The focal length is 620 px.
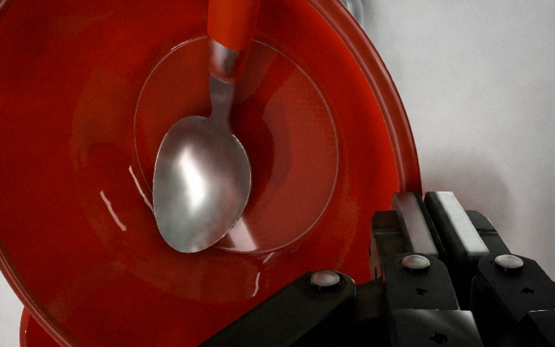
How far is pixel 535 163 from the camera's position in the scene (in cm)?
31.4

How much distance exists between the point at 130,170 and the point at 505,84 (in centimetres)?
18.5

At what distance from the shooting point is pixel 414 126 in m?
0.329

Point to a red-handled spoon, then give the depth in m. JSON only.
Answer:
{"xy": [183, 205], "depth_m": 0.253}

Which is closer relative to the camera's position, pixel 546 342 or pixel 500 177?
pixel 546 342

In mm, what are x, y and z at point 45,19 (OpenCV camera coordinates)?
(-78, -52, 210)

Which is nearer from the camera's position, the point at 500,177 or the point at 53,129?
the point at 53,129

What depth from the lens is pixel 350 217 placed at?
0.727ft

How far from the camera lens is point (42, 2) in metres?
0.202

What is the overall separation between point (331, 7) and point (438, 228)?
6.1 cm

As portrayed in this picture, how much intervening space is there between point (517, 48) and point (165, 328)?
8.16 inches

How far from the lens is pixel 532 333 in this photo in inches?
3.82

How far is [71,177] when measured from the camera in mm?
249

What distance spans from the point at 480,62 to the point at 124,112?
0.174 m

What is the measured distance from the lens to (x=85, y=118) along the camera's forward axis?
0.809 ft

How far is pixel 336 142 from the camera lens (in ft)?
0.734

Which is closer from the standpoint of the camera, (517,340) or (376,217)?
(517,340)

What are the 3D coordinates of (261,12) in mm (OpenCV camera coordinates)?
(-5, -54, 211)
